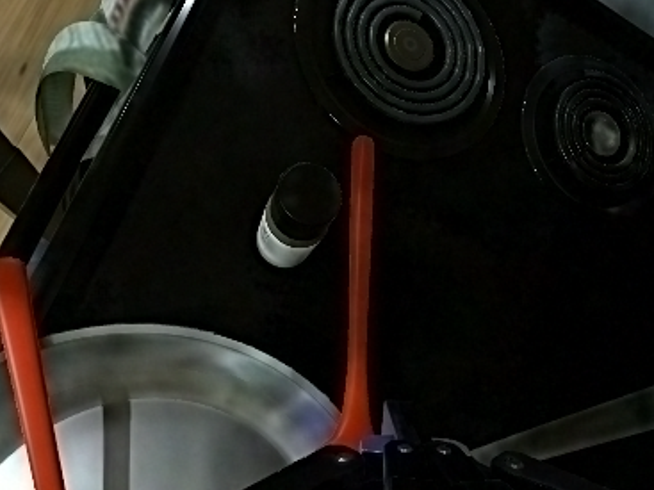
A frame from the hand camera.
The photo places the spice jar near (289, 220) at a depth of 9.8 in.
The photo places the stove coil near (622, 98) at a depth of 18.7 in.
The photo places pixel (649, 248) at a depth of 17.5 in.
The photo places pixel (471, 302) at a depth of 14.6 in.
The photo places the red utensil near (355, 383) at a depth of 10.0 in.
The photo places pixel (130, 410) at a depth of 10.2 in.
